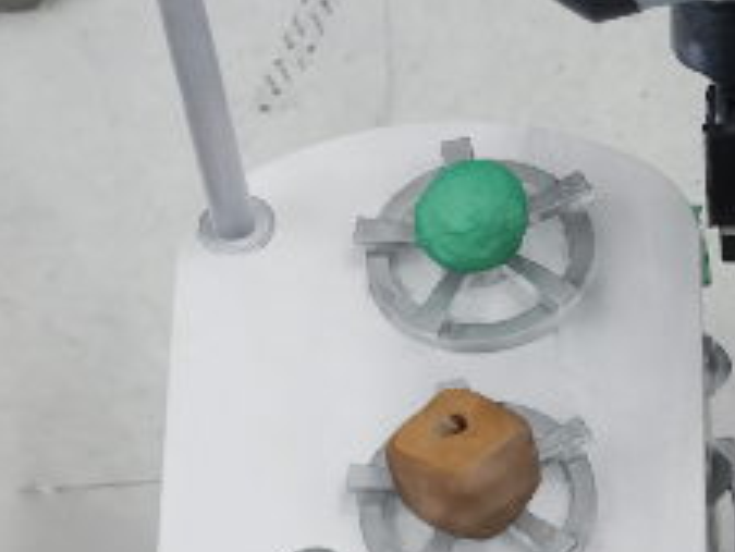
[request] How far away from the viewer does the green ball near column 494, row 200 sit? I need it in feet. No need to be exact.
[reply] around 9 ft
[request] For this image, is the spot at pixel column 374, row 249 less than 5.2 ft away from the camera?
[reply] no
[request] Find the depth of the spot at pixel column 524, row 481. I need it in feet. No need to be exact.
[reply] around 9 ft
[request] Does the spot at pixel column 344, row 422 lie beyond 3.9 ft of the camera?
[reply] yes
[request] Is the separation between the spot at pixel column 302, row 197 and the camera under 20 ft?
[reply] yes
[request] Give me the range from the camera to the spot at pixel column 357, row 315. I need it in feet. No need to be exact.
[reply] around 9 ft
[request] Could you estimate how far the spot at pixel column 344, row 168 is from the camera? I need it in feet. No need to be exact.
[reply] around 9 ft
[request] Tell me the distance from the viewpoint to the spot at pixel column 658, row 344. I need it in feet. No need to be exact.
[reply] around 9 ft
